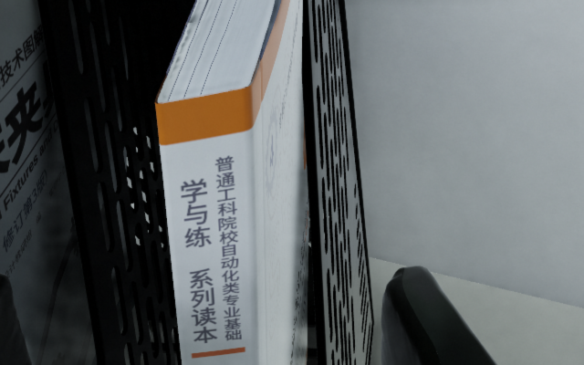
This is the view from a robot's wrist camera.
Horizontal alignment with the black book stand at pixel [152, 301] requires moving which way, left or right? Left!
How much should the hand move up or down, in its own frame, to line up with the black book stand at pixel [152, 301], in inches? The gripper should go 5 inches down.
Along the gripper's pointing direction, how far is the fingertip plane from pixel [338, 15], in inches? Pixel [338, 15]: 8 inches.
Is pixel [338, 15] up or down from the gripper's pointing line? It's down.
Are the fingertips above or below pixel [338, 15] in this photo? The fingertips appear below pixel [338, 15] in the photo.
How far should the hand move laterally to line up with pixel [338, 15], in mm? Looks like 32 millimetres to the right.
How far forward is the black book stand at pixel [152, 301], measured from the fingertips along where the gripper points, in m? About 0.15 metres.
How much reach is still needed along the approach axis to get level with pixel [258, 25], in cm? Something like 3 centimetres.
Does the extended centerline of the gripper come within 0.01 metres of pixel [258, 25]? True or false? False.
